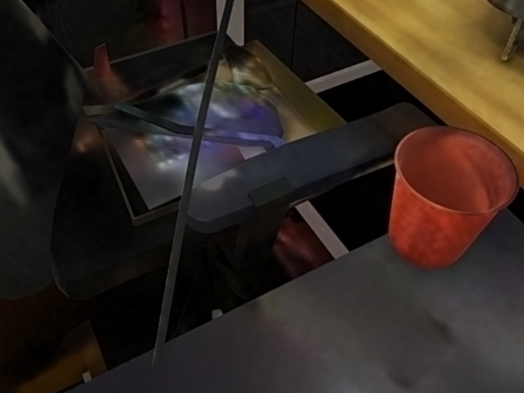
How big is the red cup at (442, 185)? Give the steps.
Actual size ≈ 10.1 cm
Edge pixels: (390, 240), (487, 138)
Size in the image = √((487 − 390)² + (240 − 138)²) = 141 px
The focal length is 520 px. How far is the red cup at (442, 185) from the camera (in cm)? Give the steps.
Depth = focal length × actual size / size in the image = 520 × 10.1 / 141 = 37.2 cm
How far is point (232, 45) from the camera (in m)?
0.915
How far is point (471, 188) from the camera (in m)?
0.385
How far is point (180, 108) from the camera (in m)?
0.778
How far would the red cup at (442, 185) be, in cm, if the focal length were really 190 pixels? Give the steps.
Depth = focal length × actual size / size in the image = 190 × 10.1 / 141 = 13.6 cm
